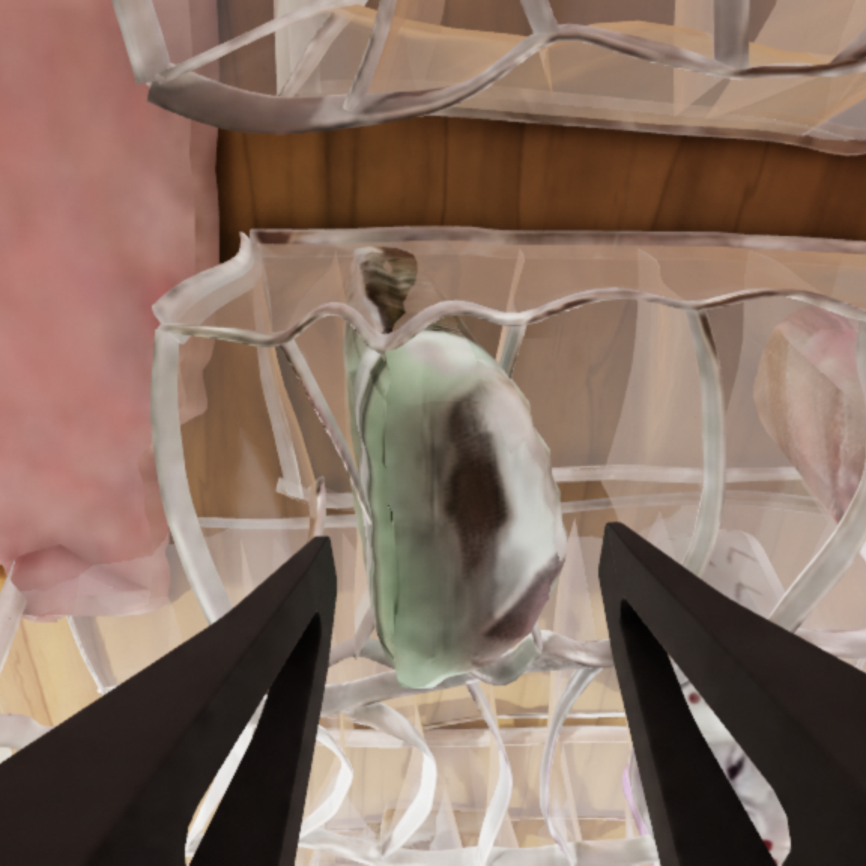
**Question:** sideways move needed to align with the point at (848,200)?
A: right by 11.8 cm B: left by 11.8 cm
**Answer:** A

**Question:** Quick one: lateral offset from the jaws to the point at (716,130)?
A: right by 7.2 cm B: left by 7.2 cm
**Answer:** A

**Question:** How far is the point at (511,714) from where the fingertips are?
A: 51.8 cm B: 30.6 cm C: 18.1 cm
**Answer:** C

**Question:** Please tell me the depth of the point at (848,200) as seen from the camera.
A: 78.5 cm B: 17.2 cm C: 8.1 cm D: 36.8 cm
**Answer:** B

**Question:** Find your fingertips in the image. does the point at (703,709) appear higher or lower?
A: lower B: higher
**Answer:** A

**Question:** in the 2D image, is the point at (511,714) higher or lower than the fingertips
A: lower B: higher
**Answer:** A

